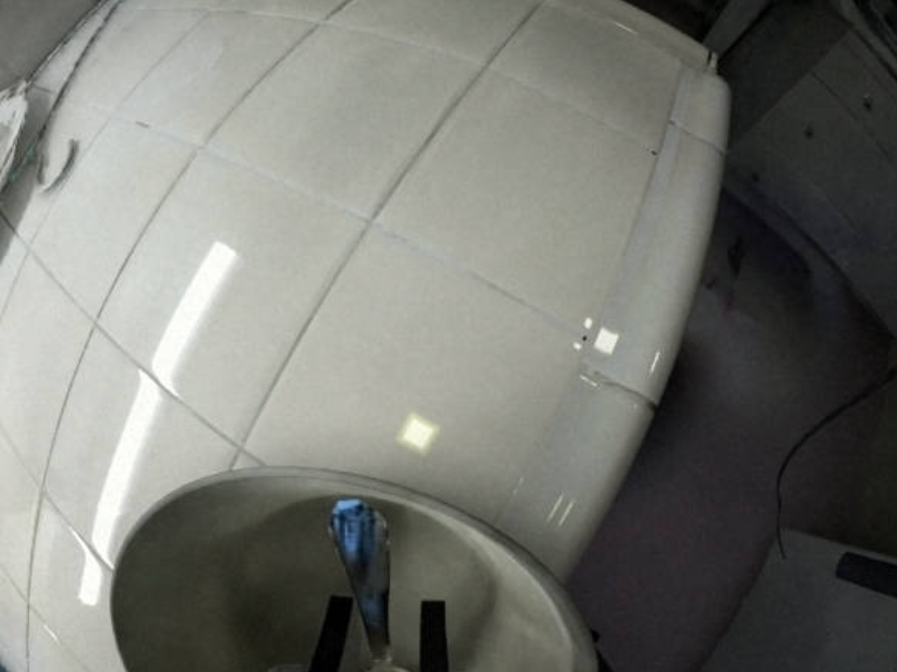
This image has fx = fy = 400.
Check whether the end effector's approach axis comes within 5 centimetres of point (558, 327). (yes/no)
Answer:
No
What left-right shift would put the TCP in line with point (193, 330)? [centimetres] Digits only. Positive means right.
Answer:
-9.3
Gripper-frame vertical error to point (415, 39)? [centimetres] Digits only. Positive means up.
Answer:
23.6
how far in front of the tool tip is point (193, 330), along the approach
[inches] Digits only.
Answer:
2.7
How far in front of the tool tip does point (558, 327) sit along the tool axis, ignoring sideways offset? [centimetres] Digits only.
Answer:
6.9
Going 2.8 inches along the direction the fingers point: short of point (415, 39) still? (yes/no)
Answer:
Yes
